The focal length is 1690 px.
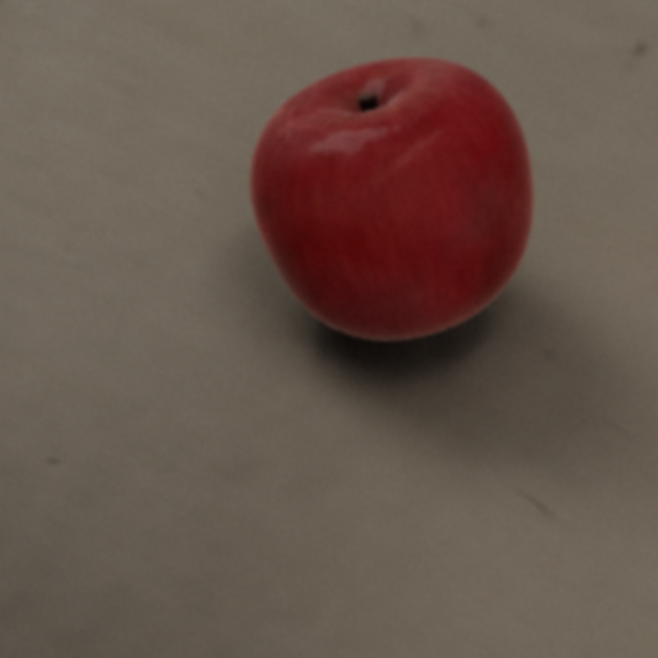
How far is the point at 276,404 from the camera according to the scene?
0.47 meters

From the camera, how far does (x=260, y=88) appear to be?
0.58 meters

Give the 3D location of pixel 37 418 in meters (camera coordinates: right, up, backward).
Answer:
(-0.079, -0.024, -0.455)

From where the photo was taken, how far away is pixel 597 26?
0.64m

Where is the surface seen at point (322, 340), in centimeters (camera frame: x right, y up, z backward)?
(-0.2, -0.3, -49.4)

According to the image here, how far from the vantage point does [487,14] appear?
638mm

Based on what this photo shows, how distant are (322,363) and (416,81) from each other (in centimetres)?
8.4

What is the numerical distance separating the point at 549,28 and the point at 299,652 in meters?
0.31

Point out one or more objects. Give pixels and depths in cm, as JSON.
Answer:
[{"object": "red toy apple", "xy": [393, 230], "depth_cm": 44.5}]

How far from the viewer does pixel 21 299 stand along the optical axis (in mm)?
489

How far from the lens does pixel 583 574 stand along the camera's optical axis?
0.44 m

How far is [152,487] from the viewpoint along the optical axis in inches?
17.41

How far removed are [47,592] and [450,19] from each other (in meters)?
0.31

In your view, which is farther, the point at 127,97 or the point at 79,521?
the point at 127,97

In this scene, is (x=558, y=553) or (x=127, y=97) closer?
(x=558, y=553)

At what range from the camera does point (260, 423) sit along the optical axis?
465mm
